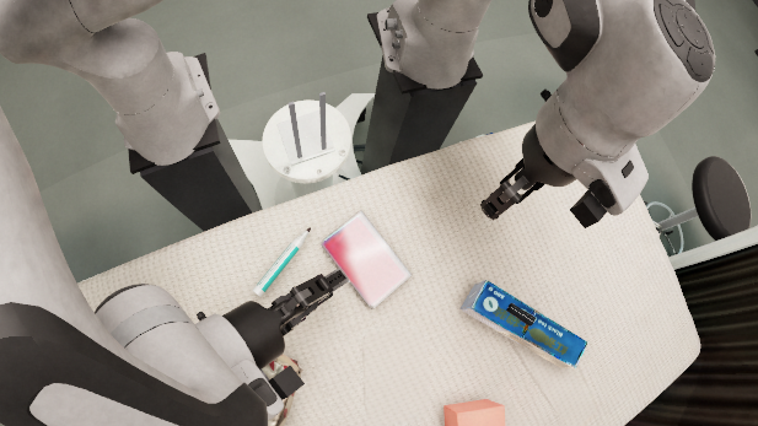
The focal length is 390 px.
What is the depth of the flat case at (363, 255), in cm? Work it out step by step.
Actual span ≈ 12.7 cm
Opposite edges: (339, 225), (392, 293)
Span in pixels = sqrt((392 - 339)^2 + (293 - 225)^2) = 86 px
Distance from the camera = focal length * actual span / span in pixels = 390 * 12.7 / 86 = 57.6 cm
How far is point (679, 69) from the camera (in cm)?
20.5
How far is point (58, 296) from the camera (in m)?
0.108
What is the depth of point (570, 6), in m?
0.257
